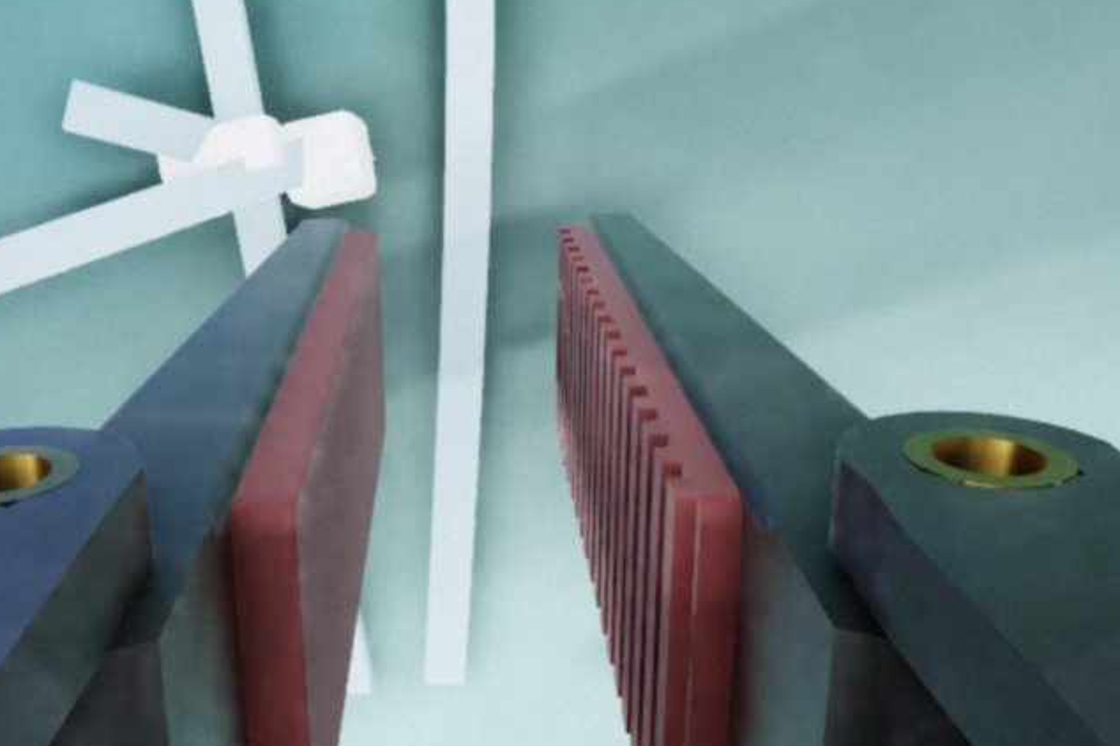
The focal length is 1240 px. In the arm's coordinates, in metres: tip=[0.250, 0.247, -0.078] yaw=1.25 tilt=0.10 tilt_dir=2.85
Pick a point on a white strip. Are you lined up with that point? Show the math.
White strip: pixel (479, 13)
Spot straight below the gripper: (468, 319)
Offset right in the image ≈ 0.001 m
Offset up in the image ≈ 0.032 m
Image right, in the arm's axes = (cos(yaw), sin(yaw)) = (cos(1.25), sin(1.25)) = (0.315, 0.949)
Image up, in the arm's axes = (-sin(yaw), cos(yaw)) = (-0.949, 0.315)
Move = offset right × image right + offset up × image up = 0.001 × (0.315, 0.949) + 0.032 × (-0.949, 0.315) = (-0.030, 0.011) m
New position = tip + move = (0.250, 0.247) + (-0.030, 0.011) = (0.220, 0.258) m
Distance to move = √((-0.030)² + 0.011²) = 0.032 m
Lined up (within 0.02 m)? 0.032 ≥ 0.02, so no
